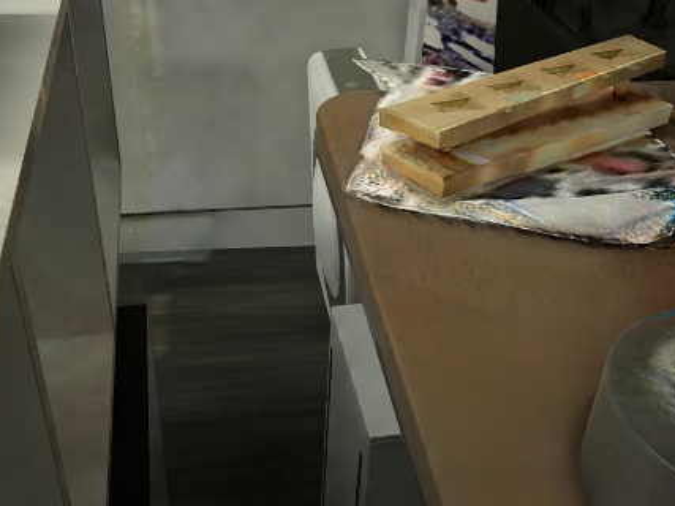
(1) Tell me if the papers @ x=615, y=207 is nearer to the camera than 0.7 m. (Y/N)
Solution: Y
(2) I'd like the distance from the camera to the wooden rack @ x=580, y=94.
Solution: 0.530 m
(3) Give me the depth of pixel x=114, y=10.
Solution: 1.523 m
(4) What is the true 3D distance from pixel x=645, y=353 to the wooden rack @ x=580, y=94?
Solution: 0.250 m
